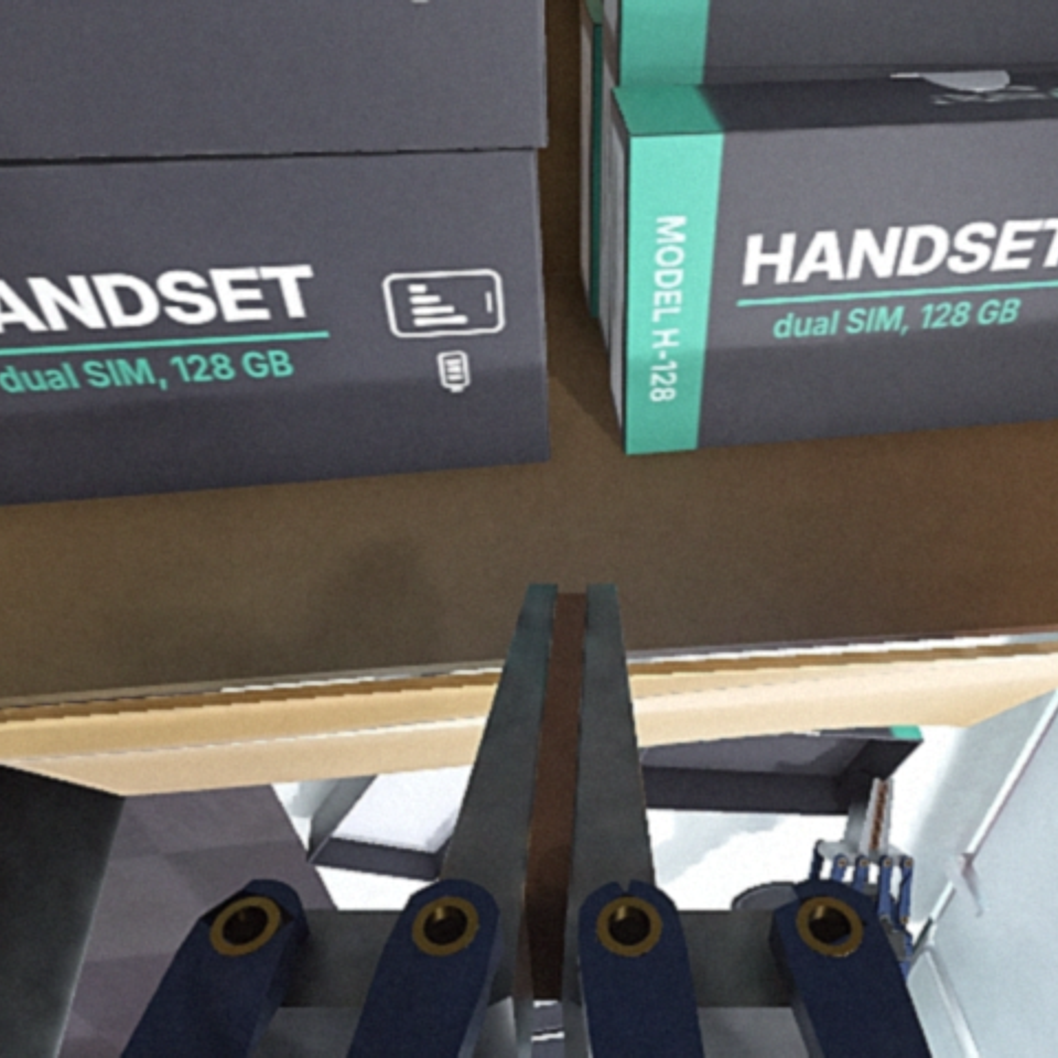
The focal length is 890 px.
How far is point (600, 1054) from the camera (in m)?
0.07
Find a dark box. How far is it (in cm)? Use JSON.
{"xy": [1021, 239], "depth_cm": 26.3}
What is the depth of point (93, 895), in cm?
59.7
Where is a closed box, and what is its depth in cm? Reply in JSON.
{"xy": [657, 76], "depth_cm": 25.7}
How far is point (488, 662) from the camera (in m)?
0.24
